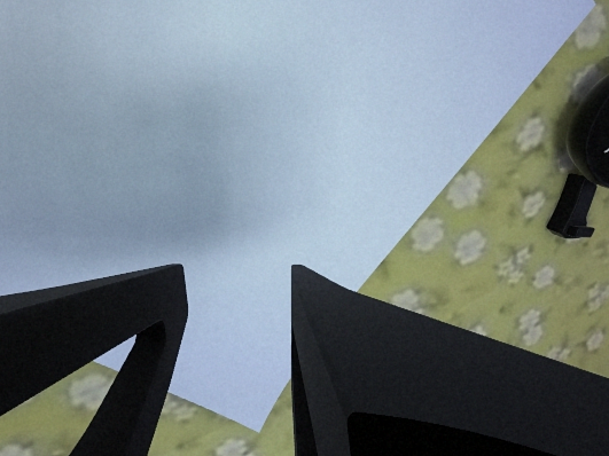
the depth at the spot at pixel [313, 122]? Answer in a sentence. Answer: The camera sees the spot at pixel [313, 122] at a depth of 15.8 centimeters.
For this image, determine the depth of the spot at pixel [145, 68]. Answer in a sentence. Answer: From the lens, the spot at pixel [145, 68] is about 13.0 centimeters away.
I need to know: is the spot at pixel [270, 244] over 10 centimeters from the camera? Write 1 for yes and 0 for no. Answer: 1
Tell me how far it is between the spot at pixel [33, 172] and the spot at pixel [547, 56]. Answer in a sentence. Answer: The 3D distance between the spot at pixel [33, 172] and the spot at pixel [547, 56] comes to 25.2 centimeters.
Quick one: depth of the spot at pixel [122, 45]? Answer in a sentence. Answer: The estimated depth of the spot at pixel [122, 45] from the camera is 12.5 centimeters.
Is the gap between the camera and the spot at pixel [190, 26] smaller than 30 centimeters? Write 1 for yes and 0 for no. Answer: 1
